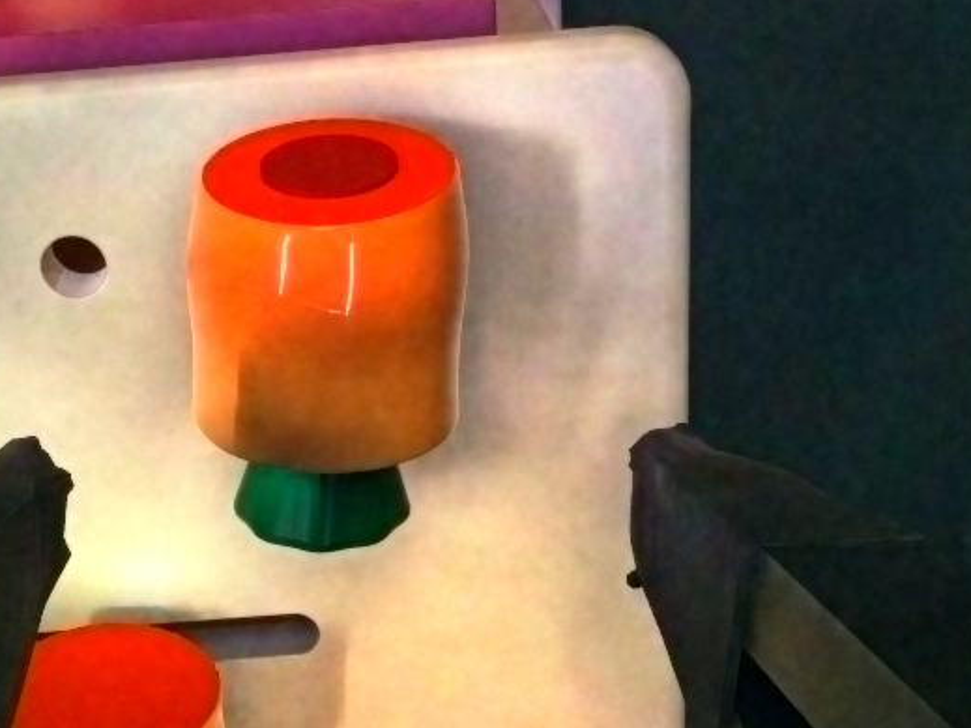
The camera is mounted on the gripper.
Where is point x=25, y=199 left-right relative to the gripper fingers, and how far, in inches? left: 1.5
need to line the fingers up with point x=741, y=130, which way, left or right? right
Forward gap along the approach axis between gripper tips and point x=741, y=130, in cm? 15.9
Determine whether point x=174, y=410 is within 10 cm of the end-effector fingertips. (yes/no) yes
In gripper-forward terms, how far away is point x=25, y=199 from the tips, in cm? 5.2
